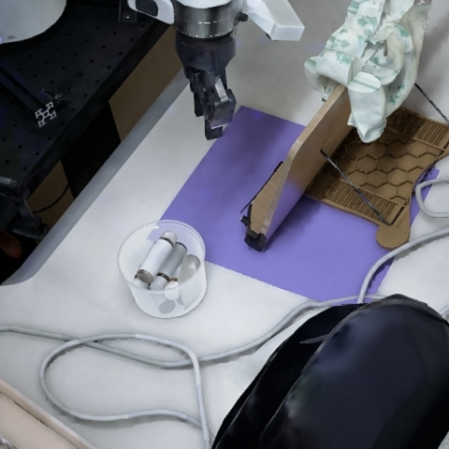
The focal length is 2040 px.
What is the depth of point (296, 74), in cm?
291.6
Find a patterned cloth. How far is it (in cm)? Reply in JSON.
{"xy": [369, 28], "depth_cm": 257.0}
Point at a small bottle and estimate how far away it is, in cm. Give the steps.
Location: (165, 244)
Endpoints: (141, 281), (168, 239)
Apparent size = √((168 - 141)² + (281 - 239)²) = 50 px
Real size ≈ 6.6 cm
Depth = focal length × real size / apparent size = 2040 × 6.6 / 50 = 269.3 cm
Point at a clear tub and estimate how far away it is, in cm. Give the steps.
Location: (126, 258)
Endpoints: (159, 220), (164, 317)
Apparent size = √((164 - 159)² + (317 - 220)²) = 97 px
Real size ≈ 13.0 cm
Depth = focal length × real size / apparent size = 2040 × 13.0 / 97 = 273.4 cm
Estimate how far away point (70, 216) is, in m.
2.812
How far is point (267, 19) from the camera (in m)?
2.356
